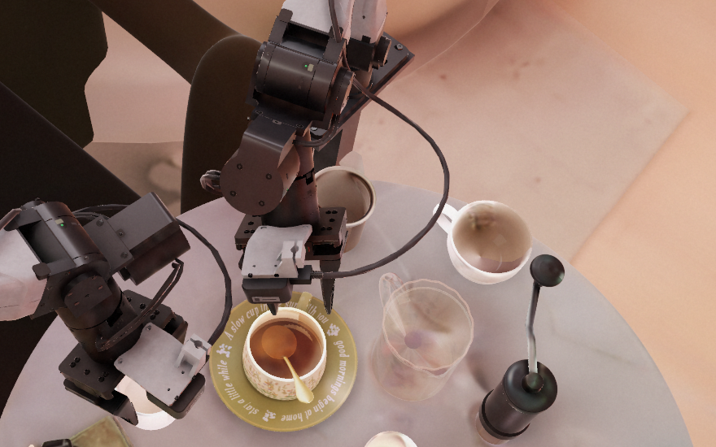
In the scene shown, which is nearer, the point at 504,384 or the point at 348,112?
the point at 504,384

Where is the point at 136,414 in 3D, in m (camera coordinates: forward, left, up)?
(0.906, 0.217, -0.187)

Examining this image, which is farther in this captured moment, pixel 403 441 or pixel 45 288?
pixel 403 441

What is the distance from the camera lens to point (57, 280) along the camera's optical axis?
70.6 centimetres

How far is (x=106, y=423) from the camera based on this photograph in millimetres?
1009

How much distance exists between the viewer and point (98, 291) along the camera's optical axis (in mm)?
752

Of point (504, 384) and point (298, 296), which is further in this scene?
point (298, 296)

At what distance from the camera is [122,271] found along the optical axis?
80.9 centimetres

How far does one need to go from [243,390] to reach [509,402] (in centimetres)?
29.9

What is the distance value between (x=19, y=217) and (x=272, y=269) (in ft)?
0.729

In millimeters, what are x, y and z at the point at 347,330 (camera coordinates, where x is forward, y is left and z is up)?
(1081, 13, -124)

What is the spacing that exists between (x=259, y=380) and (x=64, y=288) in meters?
0.339

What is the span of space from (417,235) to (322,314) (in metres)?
0.280

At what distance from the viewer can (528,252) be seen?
3.663ft

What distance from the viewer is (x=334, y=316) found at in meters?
1.088

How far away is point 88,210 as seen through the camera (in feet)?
2.853

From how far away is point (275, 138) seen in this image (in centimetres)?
77.7
